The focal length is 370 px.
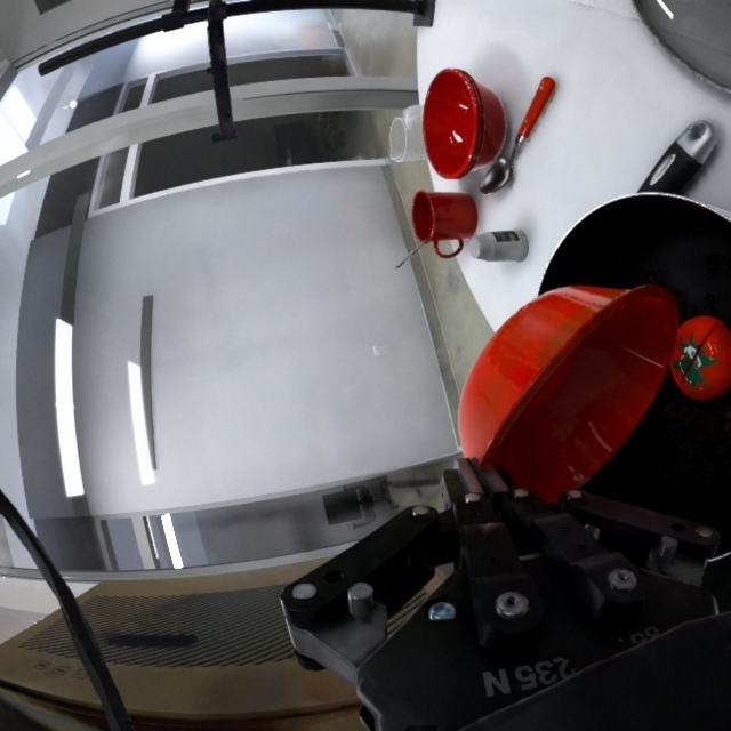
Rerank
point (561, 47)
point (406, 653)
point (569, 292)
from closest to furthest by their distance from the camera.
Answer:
point (406, 653) → point (569, 292) → point (561, 47)

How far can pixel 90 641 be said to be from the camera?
49 millimetres

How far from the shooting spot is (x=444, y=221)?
1.663ft

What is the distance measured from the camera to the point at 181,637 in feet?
0.824

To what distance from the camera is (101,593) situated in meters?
0.349

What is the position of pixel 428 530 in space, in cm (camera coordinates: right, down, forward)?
(1.9, 4.9, 10.0)

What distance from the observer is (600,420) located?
0.222 meters

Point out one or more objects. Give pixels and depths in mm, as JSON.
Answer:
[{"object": "red bowl", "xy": [591, 347], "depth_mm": 212}, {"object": "grey pepper pot", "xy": [509, 244], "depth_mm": 415}, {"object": "red mug", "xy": [430, 218], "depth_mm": 579}]

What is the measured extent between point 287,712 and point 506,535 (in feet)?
0.674

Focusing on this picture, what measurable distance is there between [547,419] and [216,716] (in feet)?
1.007

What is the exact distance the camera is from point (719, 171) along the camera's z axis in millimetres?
152

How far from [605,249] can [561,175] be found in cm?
13.6

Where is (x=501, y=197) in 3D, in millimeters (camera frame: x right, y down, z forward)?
(189, -233, 446)

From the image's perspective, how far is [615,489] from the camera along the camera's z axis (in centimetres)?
25.8

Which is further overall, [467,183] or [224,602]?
[467,183]

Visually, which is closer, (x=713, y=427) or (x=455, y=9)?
(x=713, y=427)

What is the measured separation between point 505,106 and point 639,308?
1.225 ft

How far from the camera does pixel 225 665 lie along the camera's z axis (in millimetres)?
208
